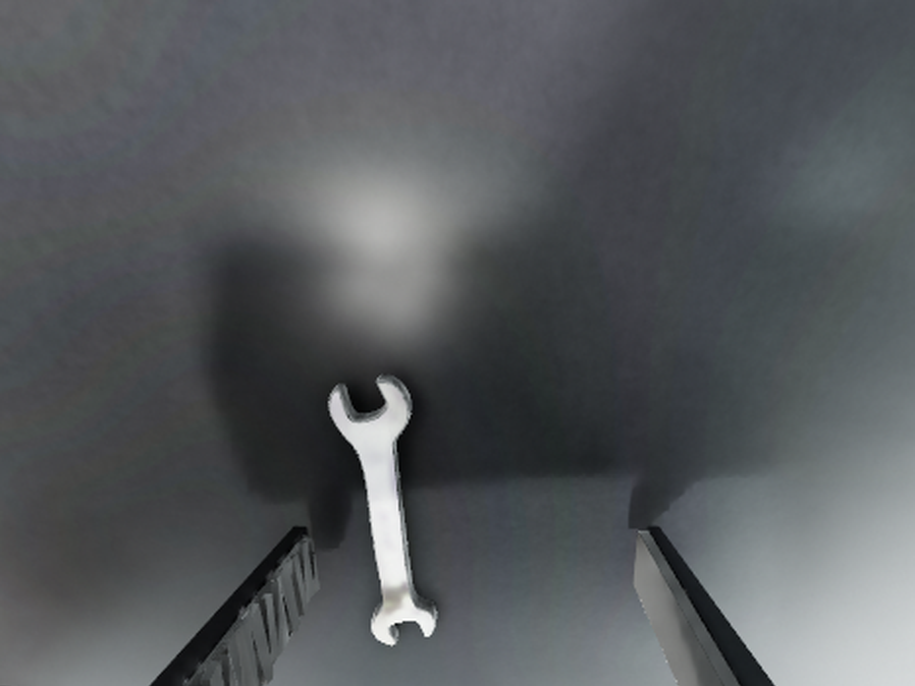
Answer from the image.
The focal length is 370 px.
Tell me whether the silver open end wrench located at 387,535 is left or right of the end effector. left
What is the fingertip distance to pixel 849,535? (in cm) 14.1
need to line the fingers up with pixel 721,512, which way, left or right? right
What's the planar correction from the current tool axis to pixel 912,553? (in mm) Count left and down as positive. [-170, 23]
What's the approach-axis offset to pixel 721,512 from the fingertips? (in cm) 1.8
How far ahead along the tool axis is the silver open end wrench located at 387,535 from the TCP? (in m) 0.005
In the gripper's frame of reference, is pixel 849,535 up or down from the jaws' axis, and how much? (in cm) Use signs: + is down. 1.2
